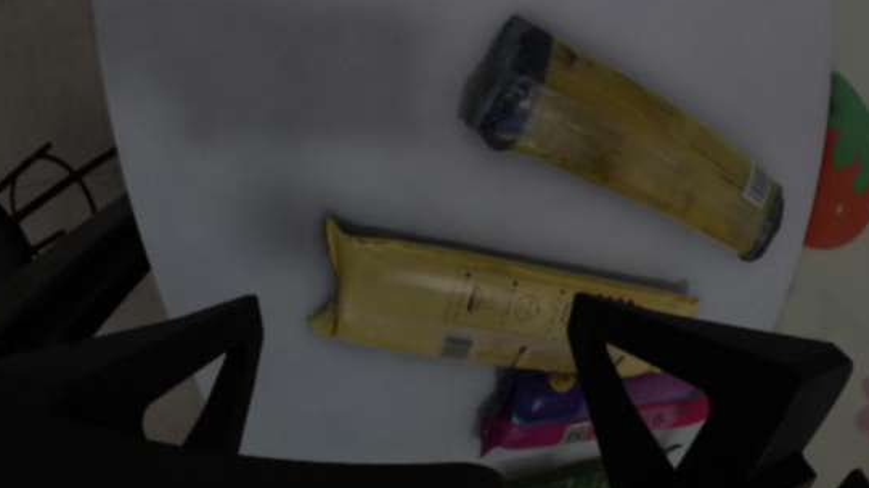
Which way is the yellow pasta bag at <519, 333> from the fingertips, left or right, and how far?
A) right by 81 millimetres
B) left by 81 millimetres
A
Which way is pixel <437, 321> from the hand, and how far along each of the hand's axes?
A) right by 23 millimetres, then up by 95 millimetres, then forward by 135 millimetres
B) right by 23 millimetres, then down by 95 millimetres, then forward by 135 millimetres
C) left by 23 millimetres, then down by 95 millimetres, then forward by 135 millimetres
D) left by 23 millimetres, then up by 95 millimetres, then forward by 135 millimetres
B
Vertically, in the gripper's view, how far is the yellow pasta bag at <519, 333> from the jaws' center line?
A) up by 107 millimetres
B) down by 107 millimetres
B
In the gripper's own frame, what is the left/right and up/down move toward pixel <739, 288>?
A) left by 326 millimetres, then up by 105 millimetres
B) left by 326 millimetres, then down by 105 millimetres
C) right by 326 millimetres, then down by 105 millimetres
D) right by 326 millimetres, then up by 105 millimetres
C
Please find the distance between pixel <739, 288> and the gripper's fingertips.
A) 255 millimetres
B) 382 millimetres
B
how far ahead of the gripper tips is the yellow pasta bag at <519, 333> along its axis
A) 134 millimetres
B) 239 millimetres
A
